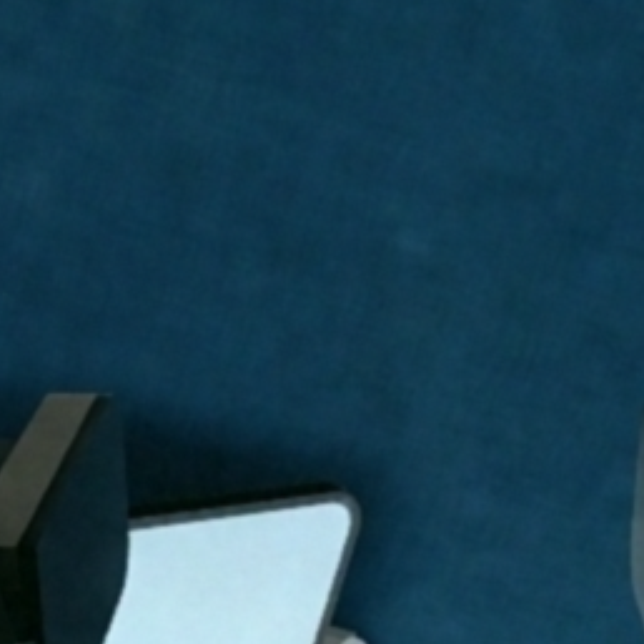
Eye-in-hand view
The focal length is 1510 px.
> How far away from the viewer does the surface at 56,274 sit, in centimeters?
41.3 cm
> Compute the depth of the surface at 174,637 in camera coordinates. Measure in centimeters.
36.9 cm
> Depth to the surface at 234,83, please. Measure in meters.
0.394 m
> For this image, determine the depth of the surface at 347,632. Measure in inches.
17.4 in
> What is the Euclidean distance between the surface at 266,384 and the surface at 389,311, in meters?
0.040 m
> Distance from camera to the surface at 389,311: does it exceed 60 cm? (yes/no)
no
